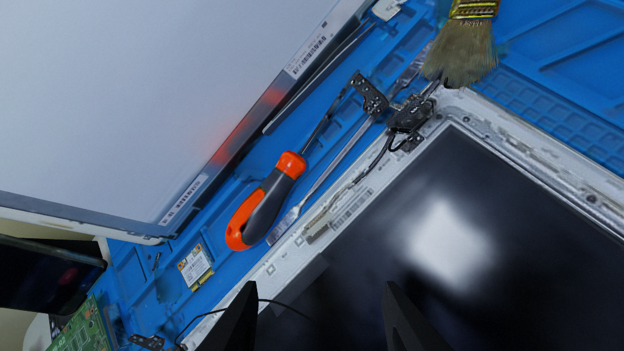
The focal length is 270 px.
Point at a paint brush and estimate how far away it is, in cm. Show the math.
Location: (471, 59)
Endpoints: (451, 87), (472, 19)
Span in pixels = sqrt((472 - 451)^2 + (87 - 19)^2) = 71 px
Real span ≈ 3.8 cm
Distance = focal length * real span / span in pixels = 270 * 3.8 / 71 = 14.5 cm
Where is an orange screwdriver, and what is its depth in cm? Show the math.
Location: (271, 195)
Endpoints: (230, 249), (300, 156)
Span in pixels = sqrt((300 - 230)^2 + (249 - 156)^2) = 116 px
Real span ≈ 7.9 cm
Distance = focal length * real span / span in pixels = 270 * 7.9 / 116 = 18.4 cm
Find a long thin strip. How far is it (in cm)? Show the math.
Location: (290, 108)
Endpoints: (264, 134), (354, 39)
Span in pixels = sqrt((354 - 264)^2 + (134 - 39)^2) = 131 px
Real span ≈ 9.5 cm
Distance = focal length * real span / span in pixels = 270 * 9.5 / 131 = 19.6 cm
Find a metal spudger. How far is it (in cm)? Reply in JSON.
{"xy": [288, 217], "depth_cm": 18.9}
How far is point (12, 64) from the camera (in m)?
0.128
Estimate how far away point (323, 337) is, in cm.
16.4
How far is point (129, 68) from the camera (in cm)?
15.0
